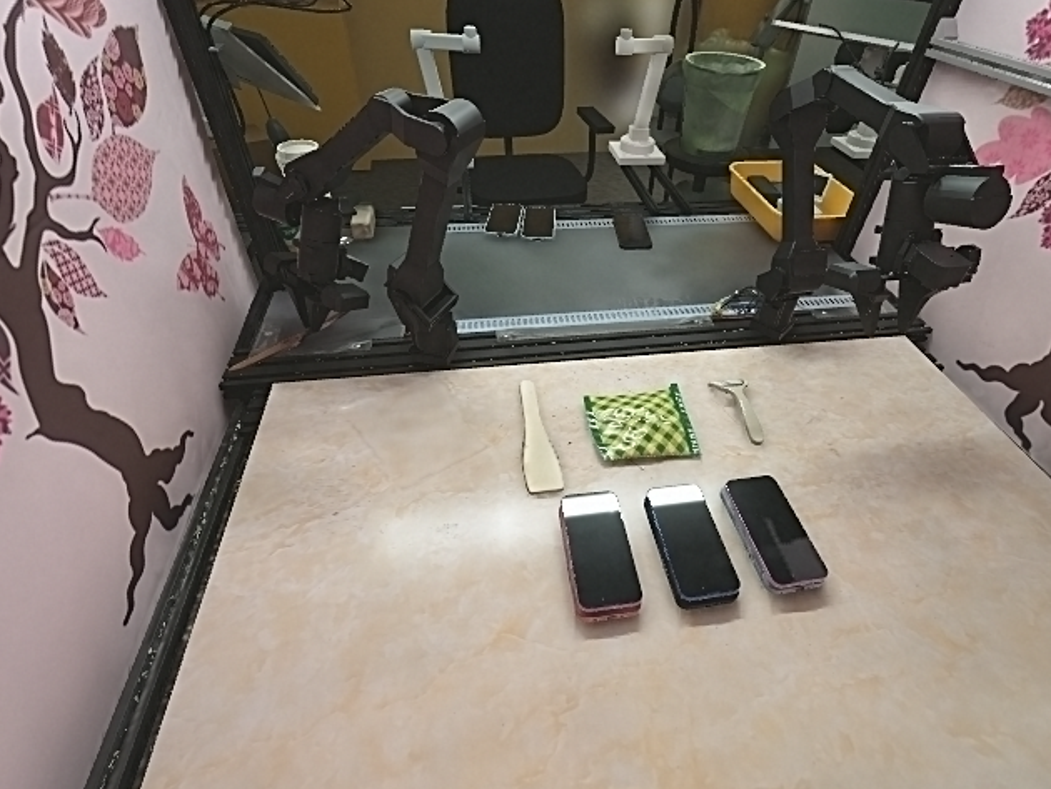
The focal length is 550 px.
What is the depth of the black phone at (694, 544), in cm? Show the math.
Physical size: about 14.4 cm
Edges: (675, 485), (712, 597)
Size in the image = sqrt((712 - 675)^2 + (597 - 485)^2) = 118 px
Distance = focal length * physical size / size in the image = 550 * 14.4 / 118 = 67.1 cm
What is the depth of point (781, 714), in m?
0.533
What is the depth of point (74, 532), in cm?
51.4
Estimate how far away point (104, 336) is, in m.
0.580
